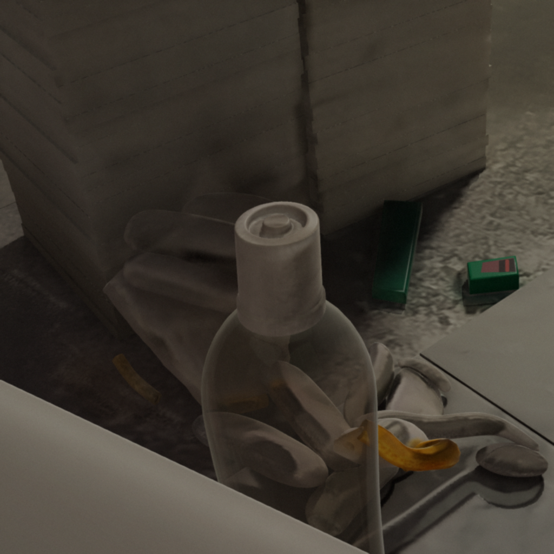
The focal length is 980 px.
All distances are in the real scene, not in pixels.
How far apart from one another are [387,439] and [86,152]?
0.248 metres

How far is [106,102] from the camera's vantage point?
1.759 feet

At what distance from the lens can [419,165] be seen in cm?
71.0

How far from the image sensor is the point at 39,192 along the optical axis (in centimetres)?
63.2

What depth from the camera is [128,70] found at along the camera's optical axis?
21.07 inches

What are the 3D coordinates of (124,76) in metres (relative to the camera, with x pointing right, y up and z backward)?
(-0.083, 0.110, -0.535)

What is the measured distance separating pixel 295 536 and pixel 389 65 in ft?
1.729

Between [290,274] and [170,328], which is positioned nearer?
[290,274]

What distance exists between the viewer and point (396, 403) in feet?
1.689

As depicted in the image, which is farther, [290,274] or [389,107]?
[389,107]

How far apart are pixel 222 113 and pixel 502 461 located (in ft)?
0.848

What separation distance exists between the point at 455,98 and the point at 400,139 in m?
0.051

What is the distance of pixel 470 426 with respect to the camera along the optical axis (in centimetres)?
48.3

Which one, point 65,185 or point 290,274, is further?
point 65,185

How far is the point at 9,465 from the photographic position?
0.574 feet

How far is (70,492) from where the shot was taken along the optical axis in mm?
169

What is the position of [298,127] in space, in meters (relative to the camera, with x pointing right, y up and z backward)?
(0.014, 0.095, -0.627)
